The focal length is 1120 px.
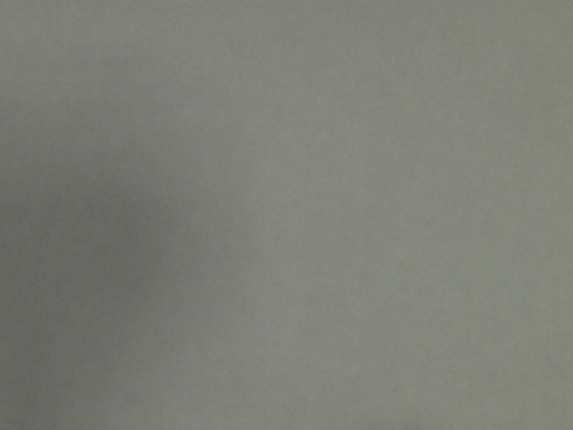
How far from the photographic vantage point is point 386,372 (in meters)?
0.16

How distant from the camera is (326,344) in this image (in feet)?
0.54

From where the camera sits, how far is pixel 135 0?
0.590 ft

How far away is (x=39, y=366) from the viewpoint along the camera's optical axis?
0.560 ft

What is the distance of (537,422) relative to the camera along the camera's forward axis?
0.520 feet

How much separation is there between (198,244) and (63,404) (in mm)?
31

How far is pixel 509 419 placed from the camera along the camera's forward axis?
159mm

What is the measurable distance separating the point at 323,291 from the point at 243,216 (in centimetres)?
1.7

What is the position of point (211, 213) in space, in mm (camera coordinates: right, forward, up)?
(-11, 171, 0)

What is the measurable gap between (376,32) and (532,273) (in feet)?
0.14

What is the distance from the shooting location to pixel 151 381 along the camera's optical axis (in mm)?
168

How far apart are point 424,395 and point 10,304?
64 millimetres

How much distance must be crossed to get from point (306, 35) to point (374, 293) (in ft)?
0.14

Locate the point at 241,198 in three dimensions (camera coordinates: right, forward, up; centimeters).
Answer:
(-0.7, 17.1, 0.2)

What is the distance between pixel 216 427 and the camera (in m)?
0.17

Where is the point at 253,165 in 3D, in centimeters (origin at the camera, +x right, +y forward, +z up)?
(-0.5, 17.2, 0.8)

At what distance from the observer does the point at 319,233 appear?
16.8cm
